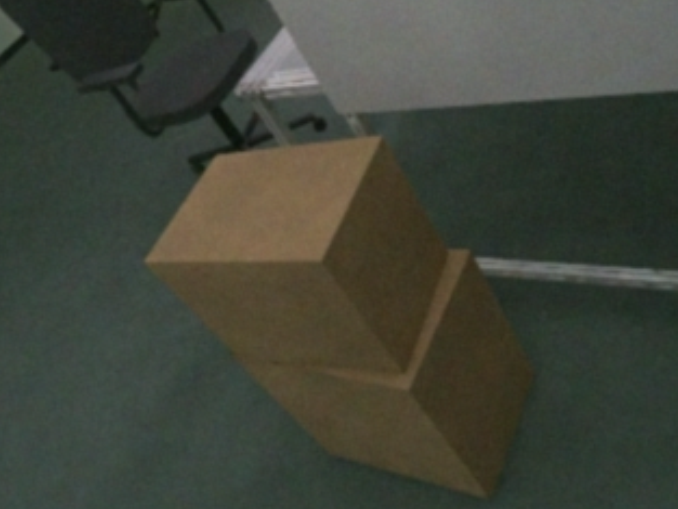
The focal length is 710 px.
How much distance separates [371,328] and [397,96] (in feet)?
1.510

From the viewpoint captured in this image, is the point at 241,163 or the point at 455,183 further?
the point at 455,183

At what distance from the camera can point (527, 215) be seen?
79.49 inches

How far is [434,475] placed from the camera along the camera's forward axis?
5.125 ft

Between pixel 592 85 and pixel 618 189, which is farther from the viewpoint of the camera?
pixel 618 189

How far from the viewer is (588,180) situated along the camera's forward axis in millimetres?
1995

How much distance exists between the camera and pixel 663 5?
0.957 meters

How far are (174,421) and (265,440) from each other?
36.0cm

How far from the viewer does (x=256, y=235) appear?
1.193 m

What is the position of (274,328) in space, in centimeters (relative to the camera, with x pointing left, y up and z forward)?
(11.8, -13.4, 131.8)

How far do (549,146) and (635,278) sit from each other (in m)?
0.792

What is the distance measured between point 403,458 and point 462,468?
0.157 metres

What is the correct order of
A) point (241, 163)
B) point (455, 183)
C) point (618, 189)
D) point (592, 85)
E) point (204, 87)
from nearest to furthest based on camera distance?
point (592, 85), point (241, 163), point (618, 189), point (455, 183), point (204, 87)

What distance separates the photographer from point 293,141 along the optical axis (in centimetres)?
167.8

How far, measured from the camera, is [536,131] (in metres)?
2.244

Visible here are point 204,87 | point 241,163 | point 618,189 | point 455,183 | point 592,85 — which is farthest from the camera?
point 204,87

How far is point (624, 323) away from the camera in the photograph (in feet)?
5.394

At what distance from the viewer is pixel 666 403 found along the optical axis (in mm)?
1476

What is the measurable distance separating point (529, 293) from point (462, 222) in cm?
37.6

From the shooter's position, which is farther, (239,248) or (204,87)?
(204,87)

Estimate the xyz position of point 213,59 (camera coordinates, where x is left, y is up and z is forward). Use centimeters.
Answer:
(45.4, 70.8, 258.3)

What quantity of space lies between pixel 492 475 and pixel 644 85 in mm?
869

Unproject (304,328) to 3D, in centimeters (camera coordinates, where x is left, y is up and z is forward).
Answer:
(6.0, -12.9, 127.1)
